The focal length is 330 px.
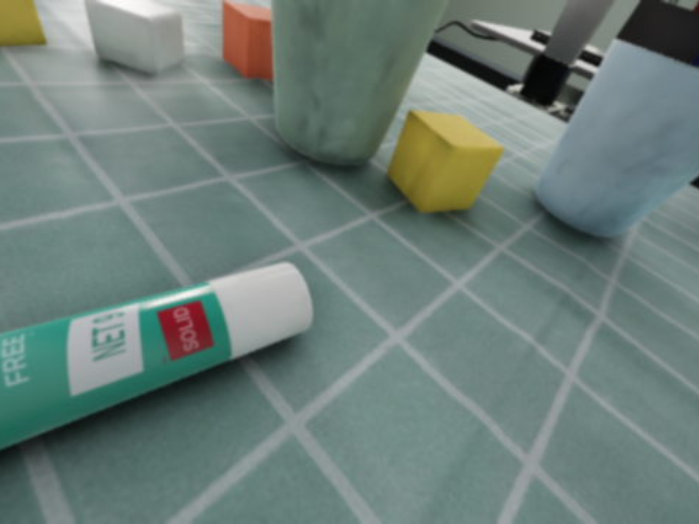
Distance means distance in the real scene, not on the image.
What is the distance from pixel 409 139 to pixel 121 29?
160 millimetres

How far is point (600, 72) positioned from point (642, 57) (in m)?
0.024

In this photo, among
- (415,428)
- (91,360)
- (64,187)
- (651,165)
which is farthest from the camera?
(651,165)

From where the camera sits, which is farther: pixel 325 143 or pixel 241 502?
pixel 325 143

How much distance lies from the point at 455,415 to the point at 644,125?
0.156 metres

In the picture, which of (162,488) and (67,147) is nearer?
(162,488)

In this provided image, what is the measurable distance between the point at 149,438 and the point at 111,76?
7.50 inches

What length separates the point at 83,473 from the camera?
6.4 centimetres

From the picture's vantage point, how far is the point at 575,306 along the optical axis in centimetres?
13.1

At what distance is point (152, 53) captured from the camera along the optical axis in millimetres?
184

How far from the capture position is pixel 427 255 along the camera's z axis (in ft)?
0.441

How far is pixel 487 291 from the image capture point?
128mm

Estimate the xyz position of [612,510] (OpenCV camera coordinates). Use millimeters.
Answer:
(66, 62, 80)

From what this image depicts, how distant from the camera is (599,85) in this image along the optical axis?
0.159m

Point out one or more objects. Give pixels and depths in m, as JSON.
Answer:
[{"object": "light blue cup", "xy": [640, 130], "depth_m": 0.145}, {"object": "white cube", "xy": [141, 35], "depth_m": 0.178}, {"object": "yellow cube", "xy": [452, 171], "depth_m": 0.145}]

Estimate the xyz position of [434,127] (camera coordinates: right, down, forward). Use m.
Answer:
(0.038, -0.060, 0.145)

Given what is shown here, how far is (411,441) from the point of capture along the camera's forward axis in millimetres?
81

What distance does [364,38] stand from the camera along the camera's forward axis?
12.3 cm
